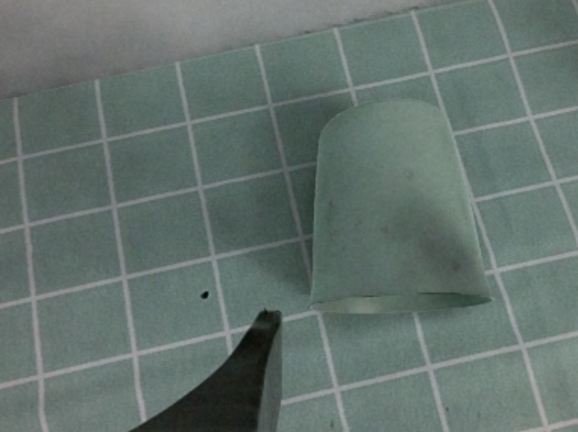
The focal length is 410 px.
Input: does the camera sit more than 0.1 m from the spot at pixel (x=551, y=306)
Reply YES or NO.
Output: YES
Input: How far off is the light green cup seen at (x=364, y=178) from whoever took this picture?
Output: 0.157 m
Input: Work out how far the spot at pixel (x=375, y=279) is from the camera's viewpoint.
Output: 0.141 m
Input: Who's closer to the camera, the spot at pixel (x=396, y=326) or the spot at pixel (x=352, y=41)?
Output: The spot at pixel (x=396, y=326)
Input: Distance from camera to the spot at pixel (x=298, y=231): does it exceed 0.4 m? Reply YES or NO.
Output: NO
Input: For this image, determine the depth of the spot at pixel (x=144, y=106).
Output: 0.237 m
